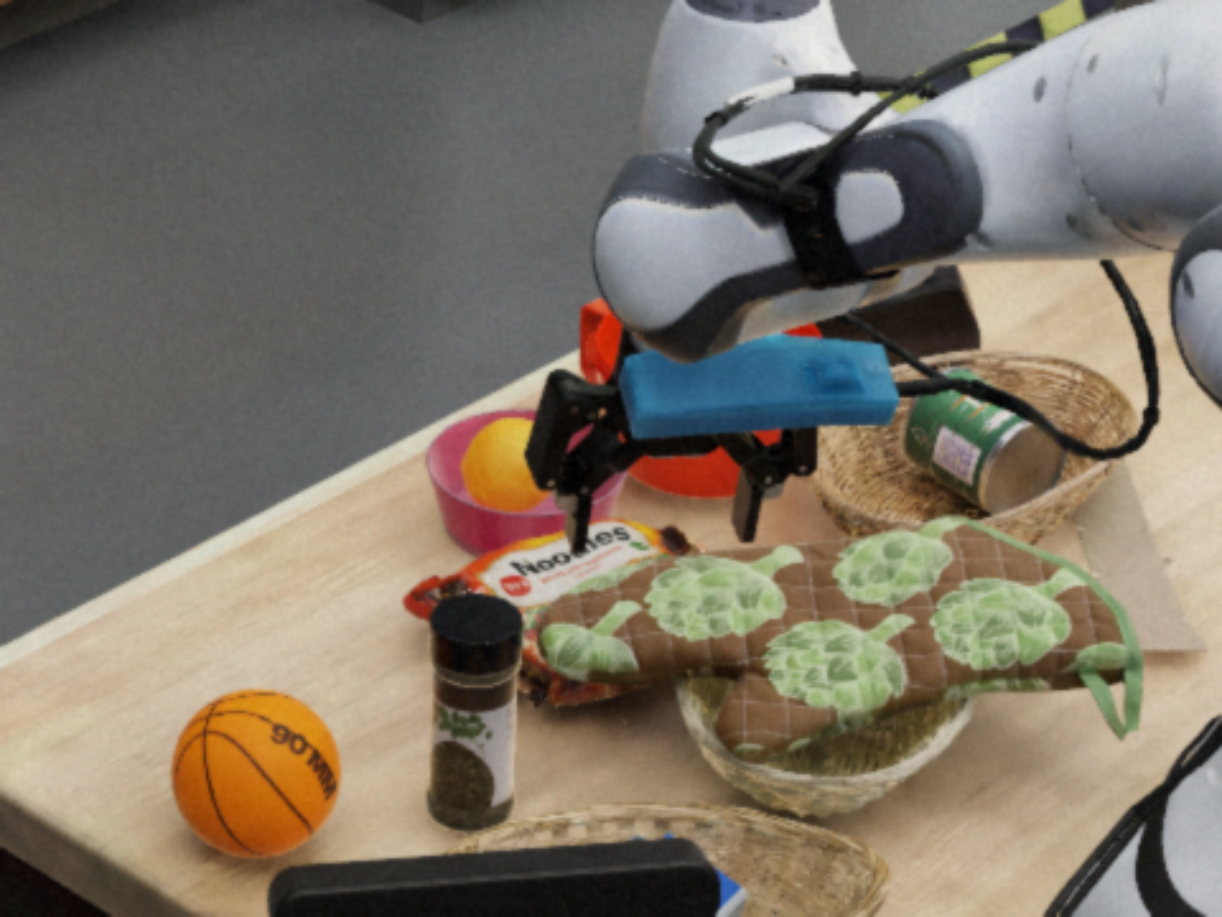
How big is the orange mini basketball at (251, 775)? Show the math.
Real size ≈ 8.7 cm
Edges: (180, 811), (330, 736)
Size in pixels = √((330 - 180)² + (811 - 736)²) = 168 px
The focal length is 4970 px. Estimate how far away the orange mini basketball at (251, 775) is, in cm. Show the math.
Distance = focal length × real size / size in pixels = 4970 × 8.7 / 168 = 257.4 cm
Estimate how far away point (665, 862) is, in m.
1.944
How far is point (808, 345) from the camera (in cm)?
247.7
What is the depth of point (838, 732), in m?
2.670
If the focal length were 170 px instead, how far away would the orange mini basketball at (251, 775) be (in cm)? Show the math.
Distance = focal length × real size / size in pixels = 170 × 8.7 / 168 = 8.8 cm
